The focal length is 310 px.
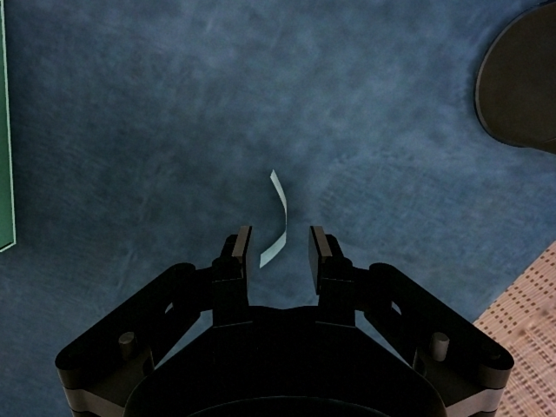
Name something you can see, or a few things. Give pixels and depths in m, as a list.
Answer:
- paper strip (264,256): 0.233 m

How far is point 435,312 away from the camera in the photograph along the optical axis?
109mm

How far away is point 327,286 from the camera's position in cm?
11.4

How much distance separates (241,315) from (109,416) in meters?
0.045

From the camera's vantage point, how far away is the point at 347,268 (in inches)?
5.31

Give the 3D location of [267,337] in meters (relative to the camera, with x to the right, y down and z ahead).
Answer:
(-0.003, 0.041, 0.099)

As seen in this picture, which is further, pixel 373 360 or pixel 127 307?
pixel 127 307

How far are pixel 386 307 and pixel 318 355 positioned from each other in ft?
0.208

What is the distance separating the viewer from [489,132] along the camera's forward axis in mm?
200

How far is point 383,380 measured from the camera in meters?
0.085

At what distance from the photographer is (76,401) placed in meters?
0.091

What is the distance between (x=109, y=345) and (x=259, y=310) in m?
0.048

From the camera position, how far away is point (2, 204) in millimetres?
217

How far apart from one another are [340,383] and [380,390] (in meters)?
0.011

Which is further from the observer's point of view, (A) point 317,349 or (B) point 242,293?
(B) point 242,293

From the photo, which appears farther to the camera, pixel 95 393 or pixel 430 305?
pixel 430 305

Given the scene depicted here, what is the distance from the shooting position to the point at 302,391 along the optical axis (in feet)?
0.268

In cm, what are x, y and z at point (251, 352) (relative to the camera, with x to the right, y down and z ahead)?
(-0.7, 3.8, 8.3)
